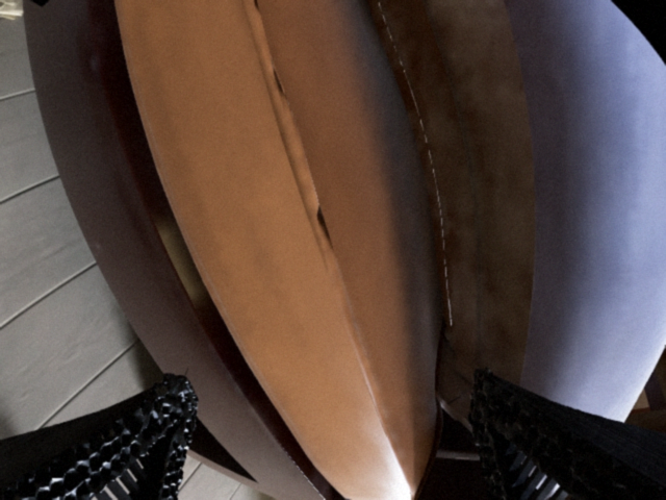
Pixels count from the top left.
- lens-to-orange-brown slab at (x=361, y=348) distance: 15.3 centimeters.
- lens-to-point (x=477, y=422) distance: 8.6 centimeters.
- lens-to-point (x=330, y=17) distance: 16.0 centimeters.
